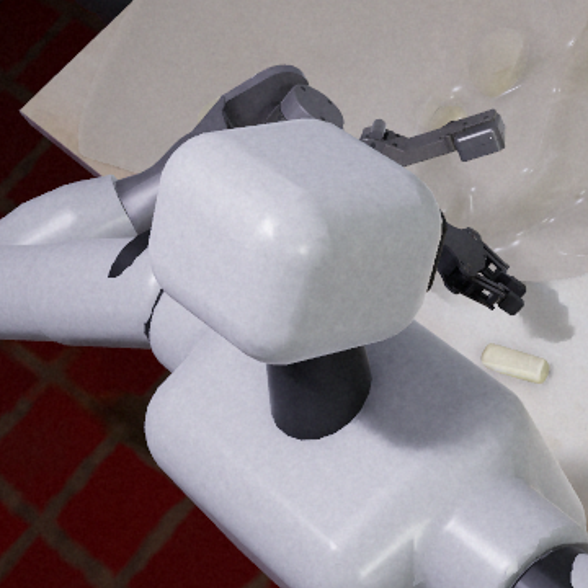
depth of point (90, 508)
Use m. It's roughly 2.94 metres from the lens.
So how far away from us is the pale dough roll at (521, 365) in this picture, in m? Looks like 1.76 metres.
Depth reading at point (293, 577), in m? About 1.22 metres.
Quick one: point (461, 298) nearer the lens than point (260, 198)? No
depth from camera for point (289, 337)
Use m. It's 1.11 metres away.
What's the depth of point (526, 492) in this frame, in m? 1.21 metres from the camera.
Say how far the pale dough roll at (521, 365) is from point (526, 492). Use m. About 0.56 metres.
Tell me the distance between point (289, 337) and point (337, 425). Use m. About 0.14 metres, straight-line.
